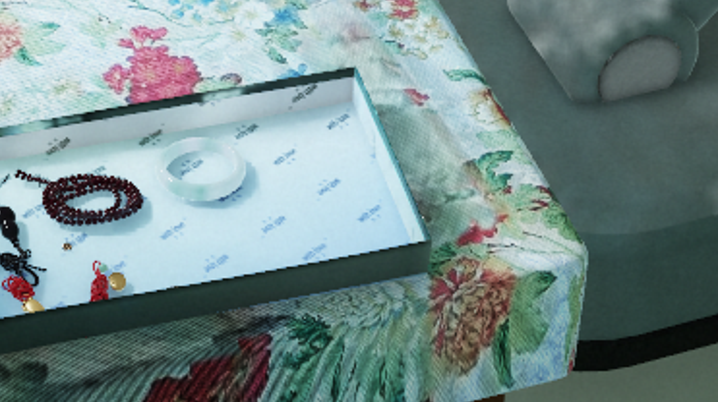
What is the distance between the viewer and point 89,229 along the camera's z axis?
154.3cm

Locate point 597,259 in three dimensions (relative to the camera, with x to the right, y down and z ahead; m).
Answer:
(0.248, 0.062, 2.099)

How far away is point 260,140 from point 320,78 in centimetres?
7.1

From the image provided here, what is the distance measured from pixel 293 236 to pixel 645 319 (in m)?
0.733

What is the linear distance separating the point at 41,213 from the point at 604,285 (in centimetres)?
76.3

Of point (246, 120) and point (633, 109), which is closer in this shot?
point (246, 120)

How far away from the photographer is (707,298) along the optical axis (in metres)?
2.186

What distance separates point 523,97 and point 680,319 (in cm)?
29.6

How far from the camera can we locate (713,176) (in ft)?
6.991

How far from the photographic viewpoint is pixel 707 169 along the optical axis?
2137mm

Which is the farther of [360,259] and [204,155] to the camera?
[204,155]

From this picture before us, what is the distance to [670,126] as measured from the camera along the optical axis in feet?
7.146

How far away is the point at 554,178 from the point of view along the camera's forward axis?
83.64 inches

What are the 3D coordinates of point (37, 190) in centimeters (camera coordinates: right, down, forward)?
(-25.4, -0.9, 157.4)

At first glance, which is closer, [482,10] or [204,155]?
[204,155]

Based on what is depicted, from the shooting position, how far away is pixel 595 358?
2.191 m

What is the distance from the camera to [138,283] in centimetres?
150.2

